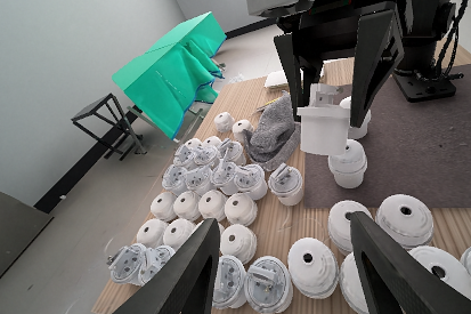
Tell me the distance between the camera and the loose cap at pixel column 160, row 211.
Answer: 349 mm
I'm trying to aim at pixel column 370, row 73 — tell me the sideways and up/down shift.
Answer: 66 mm right, 48 mm up
How far should I advance the hand so its fingertips are level with pixel column 370, row 73?
Answer: 92 mm
remaining end effector advance to pixel column 360, row 308?
Answer: 17 mm
How far is pixel column 360, row 308 displaced vertically from the end effector's aim, in the end effector frame?
Answer: 128 mm down
The gripper must shift which way to line up with the loose cap at pixel column 160, row 211, left or right?
Answer: left
How far sideways must you move the gripper to be aligned with pixel column 360, row 308?
Answer: 72 mm right
